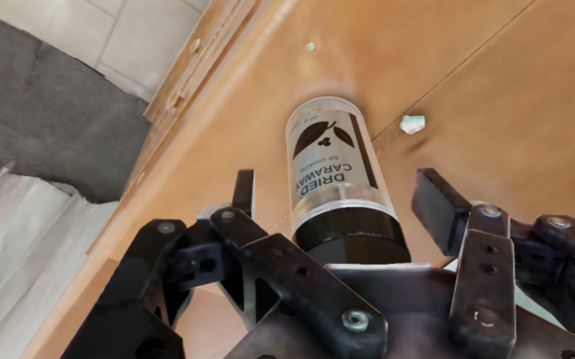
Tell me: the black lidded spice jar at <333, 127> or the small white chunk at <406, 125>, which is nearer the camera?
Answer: It's the black lidded spice jar.
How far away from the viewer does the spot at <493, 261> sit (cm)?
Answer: 9.0 cm or so.
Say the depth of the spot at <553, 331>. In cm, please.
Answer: Depth: 7.9 cm.
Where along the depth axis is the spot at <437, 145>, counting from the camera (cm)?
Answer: Close to 21.1 cm.
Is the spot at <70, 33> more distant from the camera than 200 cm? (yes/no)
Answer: No
